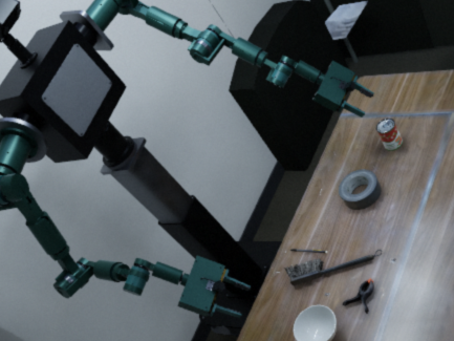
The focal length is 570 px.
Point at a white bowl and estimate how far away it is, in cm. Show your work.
Position in the image: (307, 327)
Endpoints: (293, 326), (336, 326)
Size in the image = 336 − 293 = 43 px
Actual size ≈ 13.1 cm
Depth = focal length × actual size ÷ size in the image = 570 × 13.1 ÷ 43 = 173.7 cm
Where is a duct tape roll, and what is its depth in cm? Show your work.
Position in the image: (367, 201)
Endpoints: (341, 198), (378, 180)
Size in the image = √((378 − 341)² + (198 − 180)²) = 41 px
Actual size ≈ 13.7 cm
Depth = focal length × actual size ÷ size in the image = 570 × 13.7 ÷ 41 = 190.5 cm
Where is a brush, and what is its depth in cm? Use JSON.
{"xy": [299, 276], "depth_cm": 188.8}
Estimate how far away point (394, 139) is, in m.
1.988
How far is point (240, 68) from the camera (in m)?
3.075
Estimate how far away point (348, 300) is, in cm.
176.3
